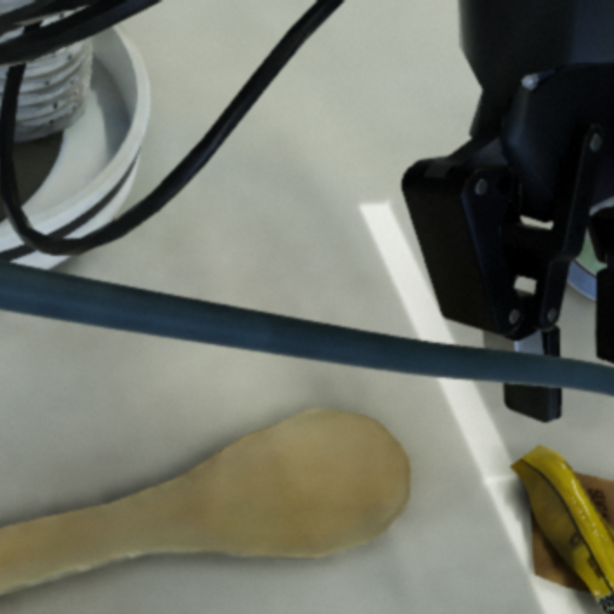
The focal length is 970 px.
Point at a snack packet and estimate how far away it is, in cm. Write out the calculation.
Pixel: (597, 564)
Edges: (556, 551), (603, 517)
Apparent size = √((603 − 556)² + (551 − 517)²) = 58 px
Physical size ≈ 2.4 cm
Depth = focal length × physical size / apparent size = 970 × 2.4 / 58 = 40.1 cm
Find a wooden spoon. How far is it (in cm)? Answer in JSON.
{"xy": [225, 501], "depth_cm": 38.2}
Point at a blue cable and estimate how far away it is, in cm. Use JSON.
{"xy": [14, 282], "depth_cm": 16.8}
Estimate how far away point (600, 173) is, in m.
0.329
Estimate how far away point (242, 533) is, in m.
0.377
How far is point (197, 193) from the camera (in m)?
0.493
